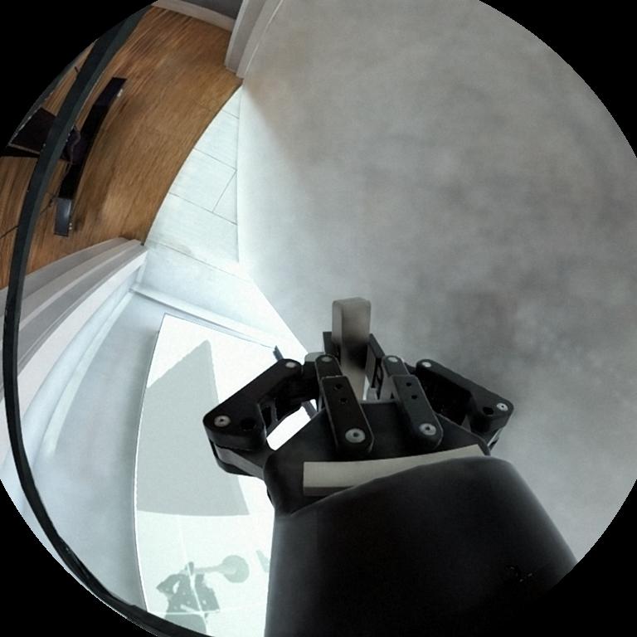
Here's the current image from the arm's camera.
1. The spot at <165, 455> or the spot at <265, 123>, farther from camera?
The spot at <265, 123>
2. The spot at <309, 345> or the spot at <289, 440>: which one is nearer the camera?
The spot at <289, 440>
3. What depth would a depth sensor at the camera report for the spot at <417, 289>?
164 mm
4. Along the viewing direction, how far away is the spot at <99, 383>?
347 mm
